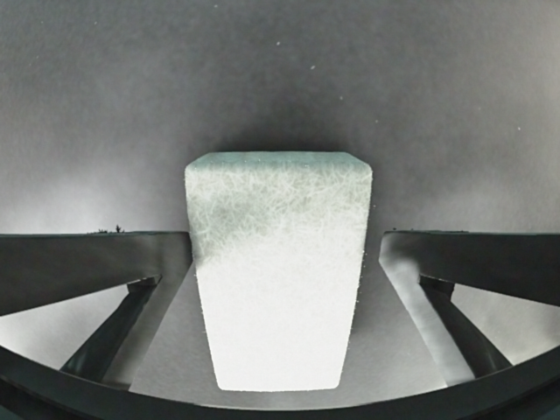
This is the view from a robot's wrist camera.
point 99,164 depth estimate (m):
0.109
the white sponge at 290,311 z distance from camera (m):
0.098
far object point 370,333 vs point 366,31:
point 370,333
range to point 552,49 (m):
0.090
